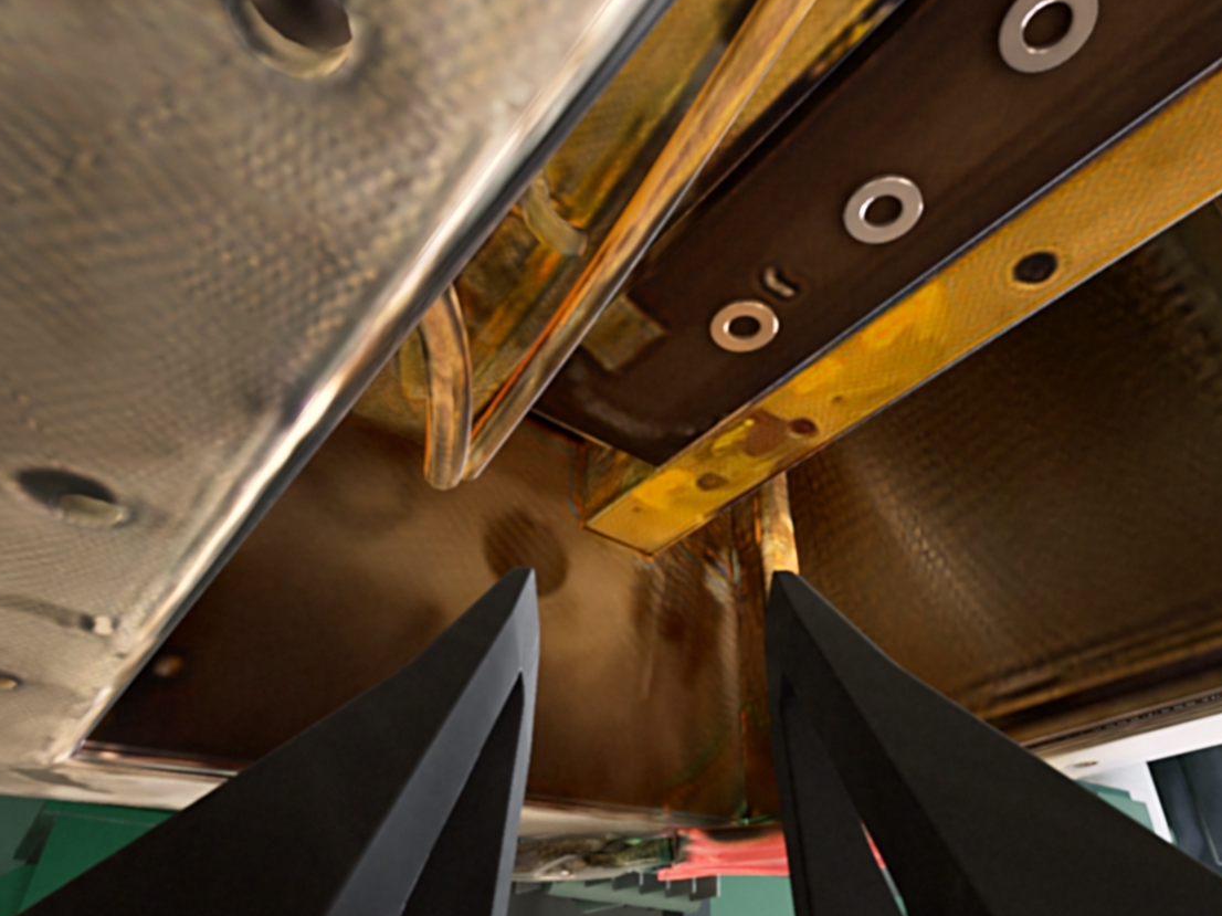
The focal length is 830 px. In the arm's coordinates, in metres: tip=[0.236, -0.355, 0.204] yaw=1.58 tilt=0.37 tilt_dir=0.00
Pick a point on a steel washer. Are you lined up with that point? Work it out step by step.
Steel washer: at (1022, 3)
Going straight down, the gripper lands at: (658, 25)
Offset right in the picture ≈ 0.088 m
Offset up in the picture ≈ 0.013 m
Picture right, in the arm's axes = (cos(yaw), sin(yaw)) = (cos(1.58), sin(1.58)) = (-0.009, 1.000)
Picture up, in the arm's axes = (-sin(yaw), cos(yaw)) = (-1.000, -0.009)
Move = offset right × picture right + offset up × picture up = 0.088 × (-0.009, 1.000) + 0.013 × (-1.000, -0.009) = (-0.014, 0.088) m
New position = tip + move = (0.236, -0.355) + (-0.014, 0.088) = (0.222, -0.267) m
Distance to move = √((-0.014)² + 0.088²) = 0.089 m
Lined up (within 0.02 m)? 0.089 ≥ 0.02, so no
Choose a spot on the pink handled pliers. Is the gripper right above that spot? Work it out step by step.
Pink handled pliers: at (750, 853)
Going straight down, the gripper lands at: (658, 25)
Offset right in the picture ≈ 0.045 m
Offset up in the picture ≈ -0.272 m
Picture right, in the arm's axes = (cos(yaw), sin(yaw)) = (cos(1.58), sin(1.58)) = (-0.009, 1.000)
Picture up, in the arm's axes = (-sin(yaw), cos(yaw)) = (-1.000, -0.009)
Move = offset right × picture right + offset up × picture up = 0.045 × (-0.009, 1.000) + (-0.272) × (-1.000, -0.009) = (0.272, 0.047) m
New position = tip + move = (0.236, -0.355) + (0.272, 0.047) = (0.508, -0.308) m
Distance to move = √(0.272² + 0.047²) = 0.276 m
Lined up (within 0.02 m)? 0.276 ≥ 0.02, so no
